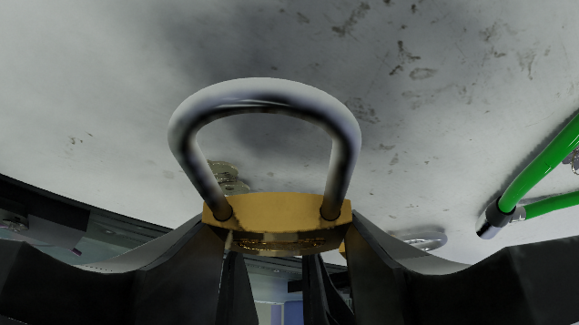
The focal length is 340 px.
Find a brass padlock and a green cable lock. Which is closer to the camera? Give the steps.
Brass padlock: pixel (271, 219), depth ≈ 12.5 cm
Green cable lock: pixel (491, 221), depth ≈ 23.4 cm
Depths: 12.5 < 23.4
Answer: brass padlock
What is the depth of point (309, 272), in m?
0.19
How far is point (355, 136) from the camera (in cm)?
7.4
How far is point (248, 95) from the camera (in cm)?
6.2
